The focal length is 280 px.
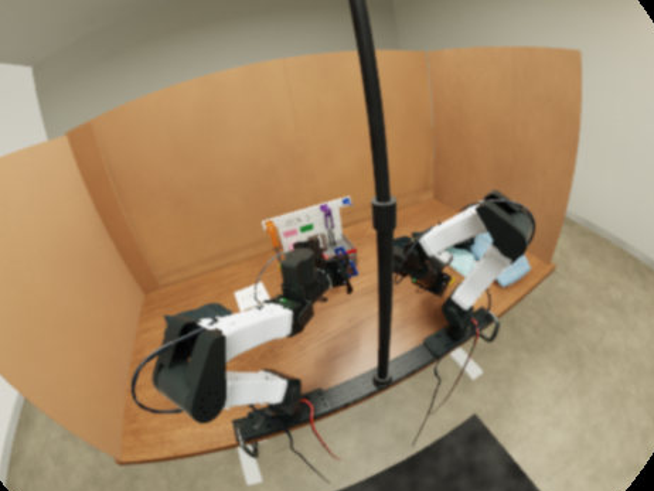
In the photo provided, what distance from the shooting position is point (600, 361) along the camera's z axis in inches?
39.31

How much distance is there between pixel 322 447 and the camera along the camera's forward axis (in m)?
1.08

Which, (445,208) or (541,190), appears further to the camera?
(445,208)

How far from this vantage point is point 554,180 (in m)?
0.73

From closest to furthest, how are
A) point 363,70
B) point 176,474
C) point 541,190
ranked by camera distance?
point 363,70
point 541,190
point 176,474

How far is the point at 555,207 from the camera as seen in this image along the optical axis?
0.76 meters

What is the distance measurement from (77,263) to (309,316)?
776 millimetres

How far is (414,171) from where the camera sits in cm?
132.5

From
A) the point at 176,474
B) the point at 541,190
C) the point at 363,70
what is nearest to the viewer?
the point at 363,70

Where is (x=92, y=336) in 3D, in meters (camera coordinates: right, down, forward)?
(-0.711, 0.285, 0.593)

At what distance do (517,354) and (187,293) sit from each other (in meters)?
1.80

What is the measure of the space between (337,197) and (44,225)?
1.15 meters

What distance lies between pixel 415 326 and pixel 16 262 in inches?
43.73

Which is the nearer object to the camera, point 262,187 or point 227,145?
point 227,145

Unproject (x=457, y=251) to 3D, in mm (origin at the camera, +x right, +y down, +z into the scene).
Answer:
(511, 24, 992)

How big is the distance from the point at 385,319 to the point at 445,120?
1097 millimetres

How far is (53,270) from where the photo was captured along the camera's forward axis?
0.49 metres

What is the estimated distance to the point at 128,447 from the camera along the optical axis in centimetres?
47.6

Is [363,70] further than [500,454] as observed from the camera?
No

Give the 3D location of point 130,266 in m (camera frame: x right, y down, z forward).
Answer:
(-0.856, 0.099, 0.991)

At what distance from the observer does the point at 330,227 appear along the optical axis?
1054mm

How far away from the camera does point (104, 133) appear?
72.5cm

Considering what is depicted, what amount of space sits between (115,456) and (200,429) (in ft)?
0.93
